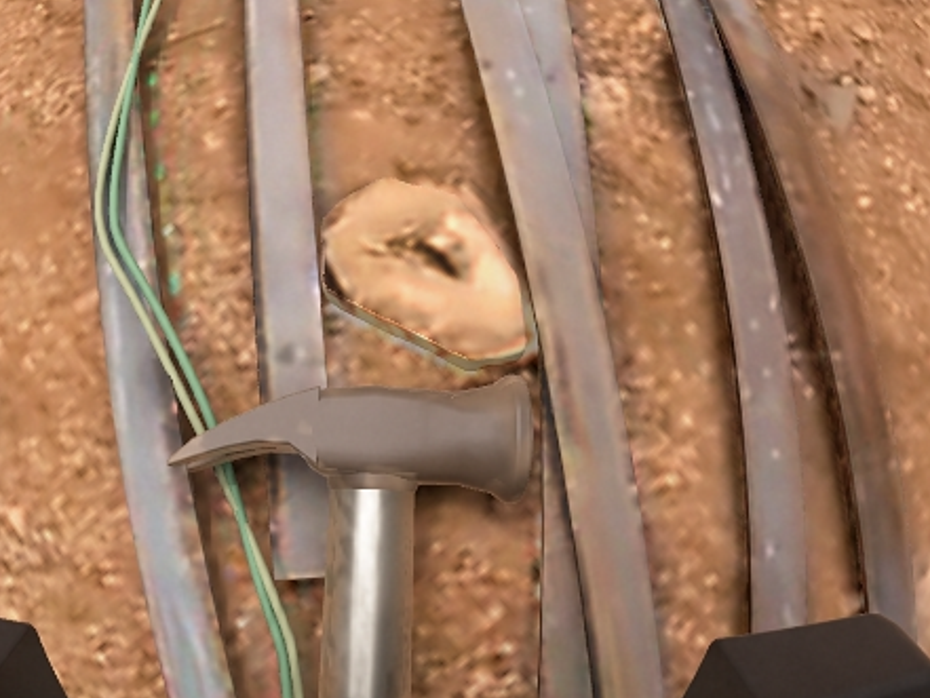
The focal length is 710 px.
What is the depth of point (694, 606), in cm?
16.8
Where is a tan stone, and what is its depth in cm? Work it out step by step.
Pixel: (462, 277)
Endpoints: (324, 217), (522, 313)
Size in the image = √((522 - 324)² + (313 - 217)²) = 220 px
Actual size ≈ 6.0 cm
Depth = focal length · actual size / size in the image = 710 · 6.0 / 220 = 19.4 cm
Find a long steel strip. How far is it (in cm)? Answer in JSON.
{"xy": [114, 28], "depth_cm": 21.8}
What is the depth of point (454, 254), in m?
0.190
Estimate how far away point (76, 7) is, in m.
0.235
